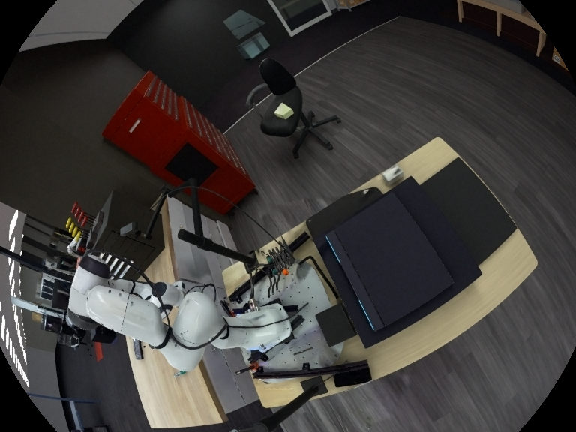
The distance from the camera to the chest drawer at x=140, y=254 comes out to 113.8 centimeters.
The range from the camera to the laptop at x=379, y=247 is 62.5 centimeters.
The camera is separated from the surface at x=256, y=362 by 75.2 centimeters.
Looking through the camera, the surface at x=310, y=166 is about 203.2 centimeters away.
